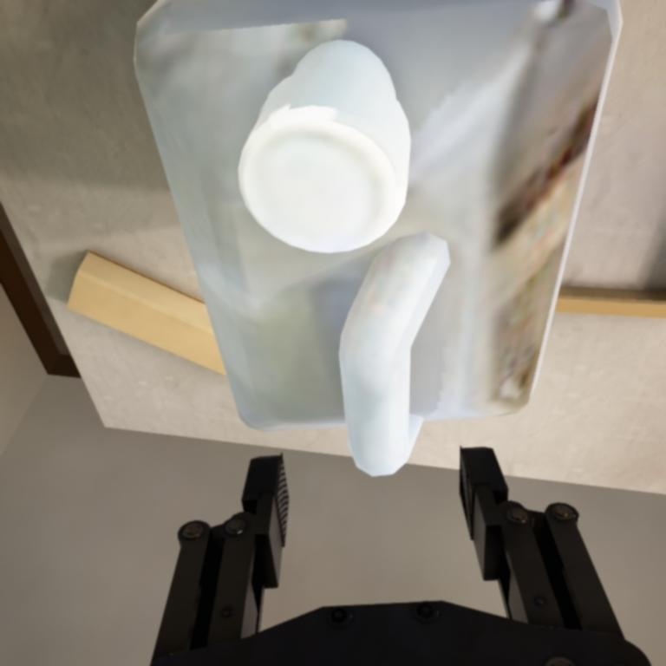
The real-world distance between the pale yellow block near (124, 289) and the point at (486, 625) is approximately 0.43m.
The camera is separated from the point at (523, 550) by 0.14m.
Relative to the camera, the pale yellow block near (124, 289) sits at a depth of 0.49m.
